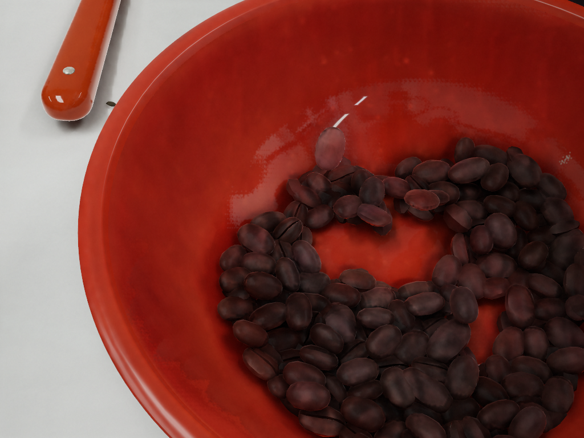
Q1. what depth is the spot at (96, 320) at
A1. roughly 14.2 cm

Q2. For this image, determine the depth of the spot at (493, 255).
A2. roughly 20.6 cm

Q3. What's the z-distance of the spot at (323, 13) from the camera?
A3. roughly 20.9 cm

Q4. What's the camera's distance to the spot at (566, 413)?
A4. roughly 17.5 cm

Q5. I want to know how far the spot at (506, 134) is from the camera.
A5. roughly 22.1 cm

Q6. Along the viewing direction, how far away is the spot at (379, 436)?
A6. roughly 17.2 cm

